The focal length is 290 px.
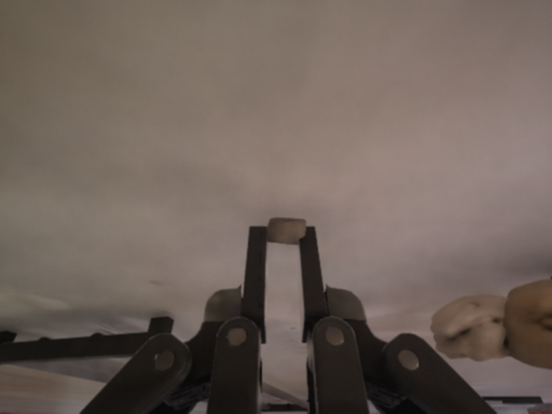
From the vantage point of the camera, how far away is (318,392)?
69 millimetres

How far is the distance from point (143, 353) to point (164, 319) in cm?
18.2

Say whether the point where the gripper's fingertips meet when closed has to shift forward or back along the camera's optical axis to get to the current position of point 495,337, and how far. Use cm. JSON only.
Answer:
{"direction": "forward", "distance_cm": 2.3}

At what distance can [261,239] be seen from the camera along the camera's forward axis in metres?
0.106

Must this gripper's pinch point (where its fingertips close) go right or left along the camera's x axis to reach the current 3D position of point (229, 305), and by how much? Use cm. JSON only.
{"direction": "left", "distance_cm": 1.8}

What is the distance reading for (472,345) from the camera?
0.485 feet

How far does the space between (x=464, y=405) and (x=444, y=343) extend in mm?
110

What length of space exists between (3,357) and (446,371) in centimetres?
35.4

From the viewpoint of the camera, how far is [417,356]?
7.5 centimetres

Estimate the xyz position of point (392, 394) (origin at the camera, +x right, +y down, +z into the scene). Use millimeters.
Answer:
(31, 49, 76)

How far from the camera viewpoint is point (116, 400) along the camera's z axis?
0.221ft

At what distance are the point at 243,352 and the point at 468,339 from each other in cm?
13.5

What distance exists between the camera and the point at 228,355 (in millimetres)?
75

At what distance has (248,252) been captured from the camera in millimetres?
102

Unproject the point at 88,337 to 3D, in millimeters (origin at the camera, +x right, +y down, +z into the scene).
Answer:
(-161, 113, 247)

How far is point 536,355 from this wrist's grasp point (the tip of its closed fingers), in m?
0.129

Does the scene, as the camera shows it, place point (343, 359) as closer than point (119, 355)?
Yes

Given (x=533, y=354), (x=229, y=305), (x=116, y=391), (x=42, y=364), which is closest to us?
(x=116, y=391)

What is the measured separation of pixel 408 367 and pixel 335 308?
24 mm

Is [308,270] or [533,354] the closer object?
[308,270]

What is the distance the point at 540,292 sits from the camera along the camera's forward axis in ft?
0.492

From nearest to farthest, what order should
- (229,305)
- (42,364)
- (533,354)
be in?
1. (229,305)
2. (533,354)
3. (42,364)

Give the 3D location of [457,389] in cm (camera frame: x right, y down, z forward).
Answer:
(4.4, 4.4, 6.9)

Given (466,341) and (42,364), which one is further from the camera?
(42,364)

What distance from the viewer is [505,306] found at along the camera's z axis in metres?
0.154

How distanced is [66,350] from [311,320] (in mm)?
261

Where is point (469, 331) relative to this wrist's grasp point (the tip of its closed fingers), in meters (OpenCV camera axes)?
(0.099, 0.051, 0.032)
